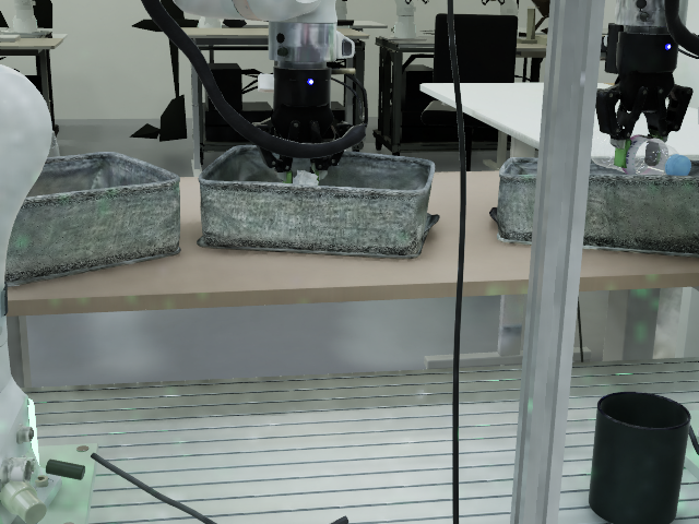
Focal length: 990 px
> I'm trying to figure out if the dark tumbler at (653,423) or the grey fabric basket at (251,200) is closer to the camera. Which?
the dark tumbler
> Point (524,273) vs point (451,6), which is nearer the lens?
point (451,6)
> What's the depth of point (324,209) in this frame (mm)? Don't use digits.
one thousand one hundred eighty-eight millimetres
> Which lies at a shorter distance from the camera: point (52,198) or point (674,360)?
point (52,198)
